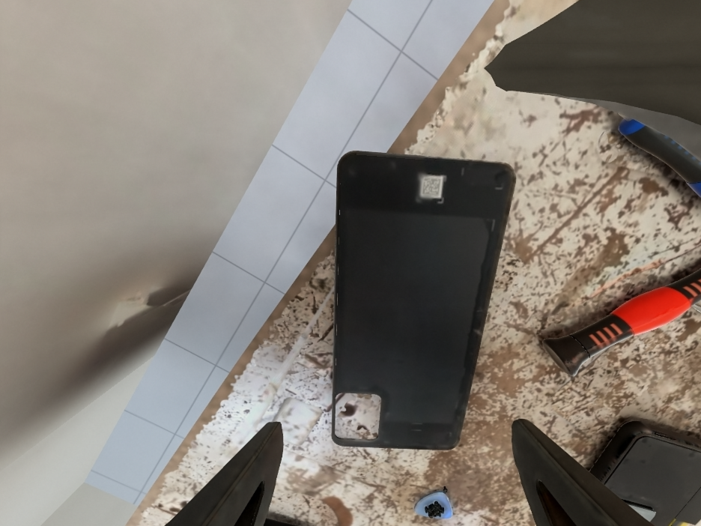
is the blue pick left of the jaws
True or false?
False.

where's the black phone back cover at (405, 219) from the tool tip, lateral vertical and depth
The TCP reaches the black phone back cover after a tool-frame translation of 0.4 centimetres to the right, 7.5 centimetres up and 2.9 centimetres forward.

The spot at (334, 339) left of the gripper? True or false?
True.

Is the target, the spot at (621, 130), left or right of where the fingers are?
To center on the spot at (621, 130), the arm must translate right.

